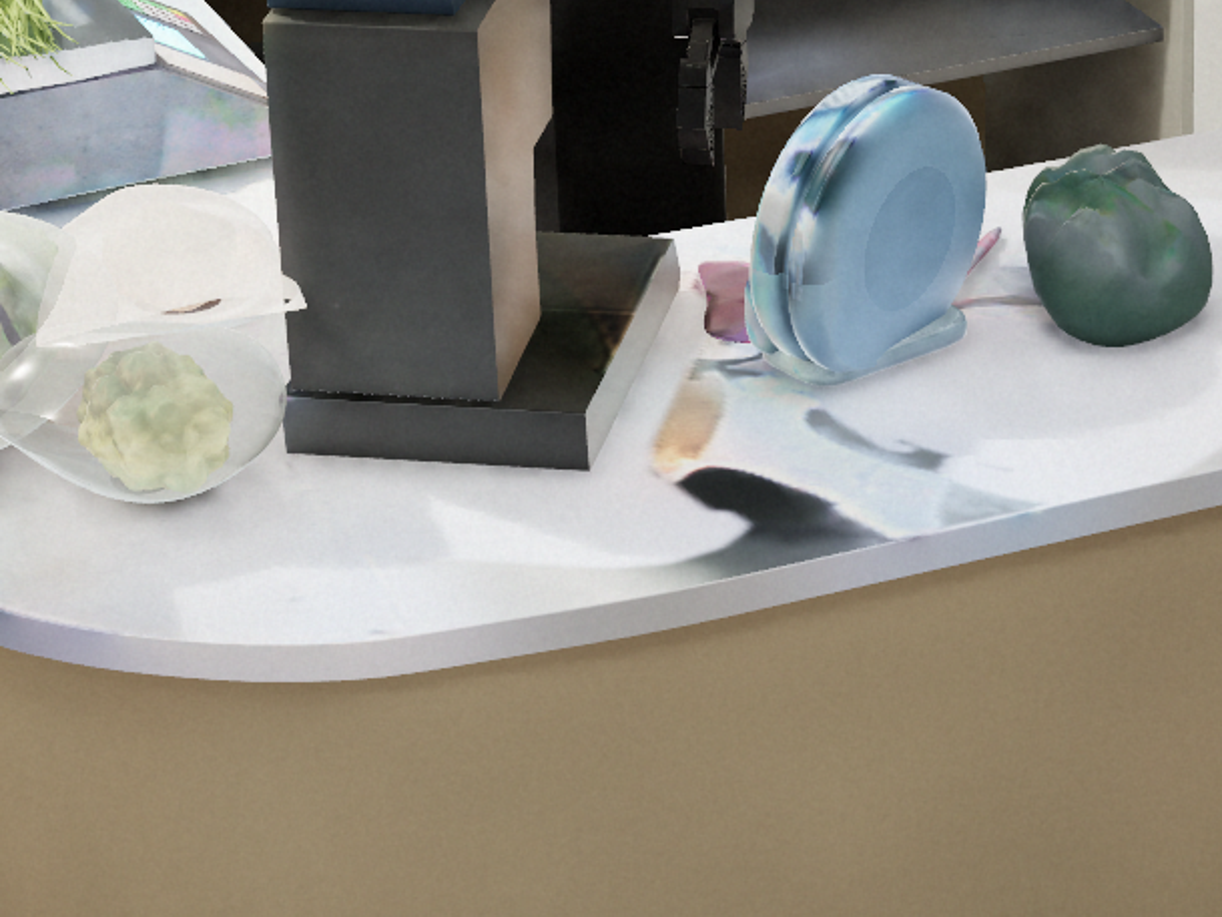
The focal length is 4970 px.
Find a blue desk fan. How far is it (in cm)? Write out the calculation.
Pixel: (843, 197)
Opposite edges: (844, 382), (890, 75)
Apparent span = sqrt((890 - 844)**2 + (382 - 75)**2) = 310 px
Actual span ~ 25.7 cm
Depth = focal length * actual span / apparent span = 4970 * 25.7 / 310 = 412.0 cm
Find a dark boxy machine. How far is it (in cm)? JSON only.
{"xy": [408, 43], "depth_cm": 386.0}
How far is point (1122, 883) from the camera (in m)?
4.119
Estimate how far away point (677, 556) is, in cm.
384.0
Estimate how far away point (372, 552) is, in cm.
386.0
